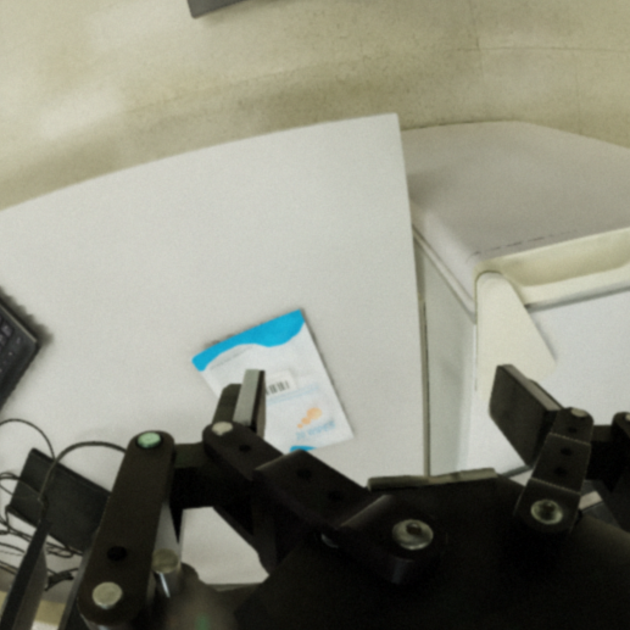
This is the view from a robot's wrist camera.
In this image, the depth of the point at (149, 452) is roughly 9.7 centimeters.
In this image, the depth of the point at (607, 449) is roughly 10.4 centimeters.
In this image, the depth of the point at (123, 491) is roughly 8.2 centimeters.
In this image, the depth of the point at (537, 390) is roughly 13.1 centimeters.
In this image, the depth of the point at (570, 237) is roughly 31.7 centimeters.
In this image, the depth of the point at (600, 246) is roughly 32.2 centimeters.
